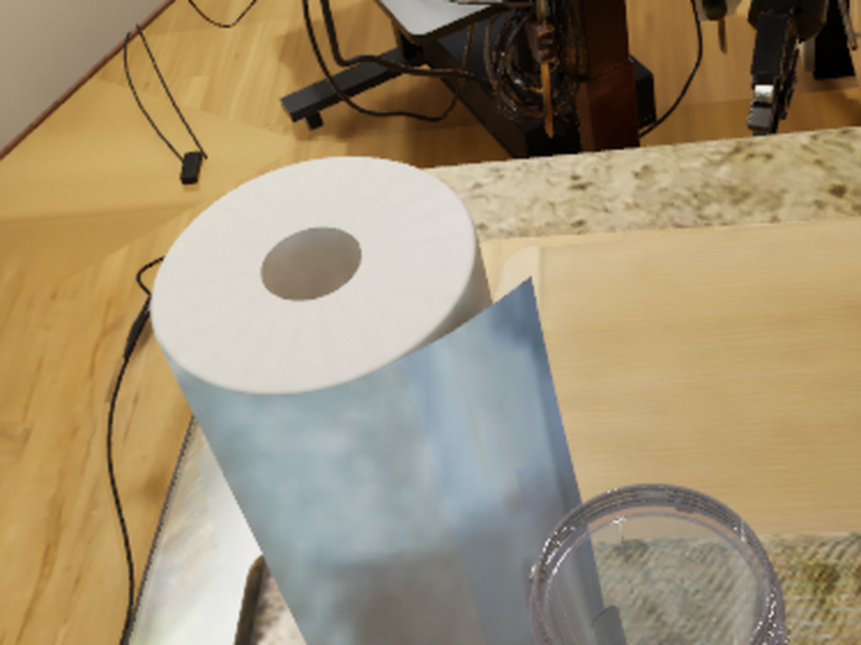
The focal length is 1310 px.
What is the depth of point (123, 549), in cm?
200.5
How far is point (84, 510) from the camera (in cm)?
207.5
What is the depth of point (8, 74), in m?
2.77
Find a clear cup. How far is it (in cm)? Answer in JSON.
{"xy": [648, 579], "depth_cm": 61.3}
